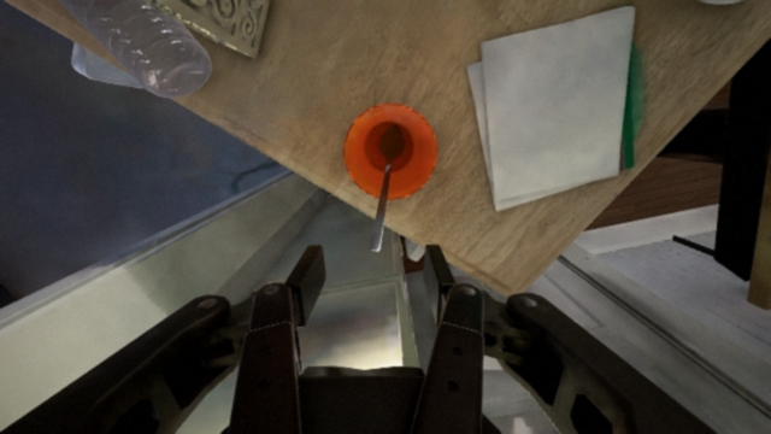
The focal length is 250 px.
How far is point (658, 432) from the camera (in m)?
0.046
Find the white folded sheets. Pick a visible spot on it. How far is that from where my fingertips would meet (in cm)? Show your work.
Where the fingertips would meet: at (375, 258), depth ≈ 13.6 cm
White folded sheets: at (566, 121), depth ≈ 26.9 cm
Ahead = object depth − fingertip depth = 26.9 − 13.6 = 13.3 cm
Right of the fingertips ≈ 20.4 cm
Down from the fingertips ≈ -12.8 cm
Distance = √(ahead² + right² + down²) = √(13.3² + 20.4² + (-12.8)²) = 27.5 cm
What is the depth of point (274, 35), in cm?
24.4
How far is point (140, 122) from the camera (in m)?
1.087
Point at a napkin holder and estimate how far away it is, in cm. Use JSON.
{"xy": [201, 10], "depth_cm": 17.4}
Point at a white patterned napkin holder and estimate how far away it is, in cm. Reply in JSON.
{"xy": [235, 16], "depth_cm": 20.1}
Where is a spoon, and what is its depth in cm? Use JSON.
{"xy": [393, 147], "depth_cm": 25.8}
